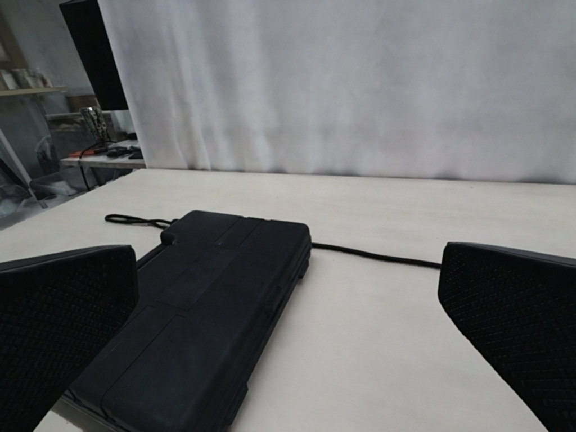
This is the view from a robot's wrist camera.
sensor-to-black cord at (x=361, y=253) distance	15 inches.
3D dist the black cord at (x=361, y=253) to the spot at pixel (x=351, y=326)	5 inches.
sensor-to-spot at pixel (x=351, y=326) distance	11 inches.
